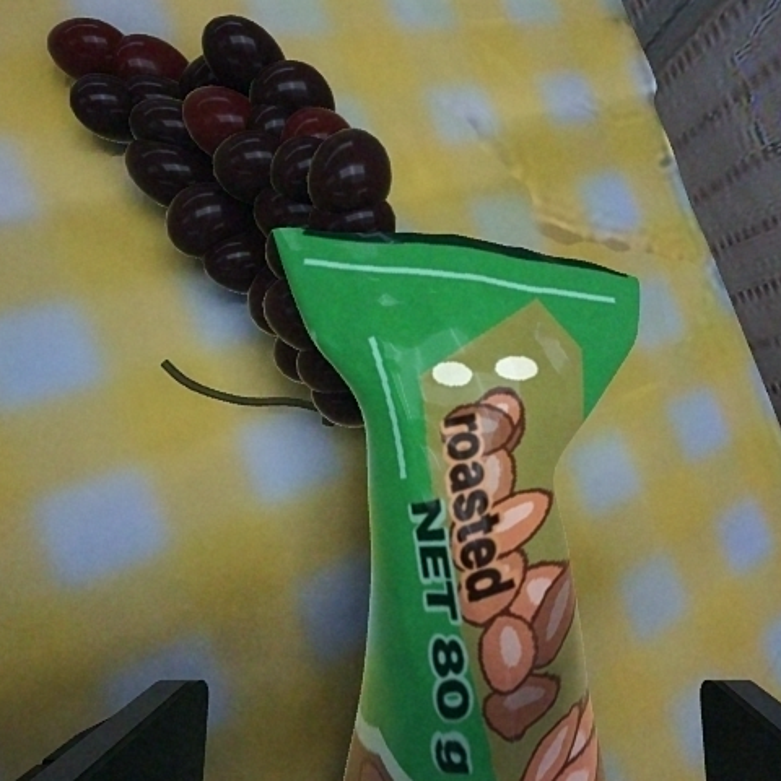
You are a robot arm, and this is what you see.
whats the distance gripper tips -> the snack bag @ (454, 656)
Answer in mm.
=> 14 millimetres
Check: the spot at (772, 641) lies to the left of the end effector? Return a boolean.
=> false
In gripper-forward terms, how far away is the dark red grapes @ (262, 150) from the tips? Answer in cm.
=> 2.0 centimetres
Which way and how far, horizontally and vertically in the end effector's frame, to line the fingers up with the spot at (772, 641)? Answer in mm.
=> 142 millimetres right, then 35 millimetres down
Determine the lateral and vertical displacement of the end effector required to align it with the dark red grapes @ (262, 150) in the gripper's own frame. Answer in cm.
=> 5.1 centimetres left, then 12.9 centimetres up
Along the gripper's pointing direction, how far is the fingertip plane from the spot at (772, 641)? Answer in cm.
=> 12.1 centimetres
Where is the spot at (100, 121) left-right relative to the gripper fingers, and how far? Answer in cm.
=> 10.3 centimetres left
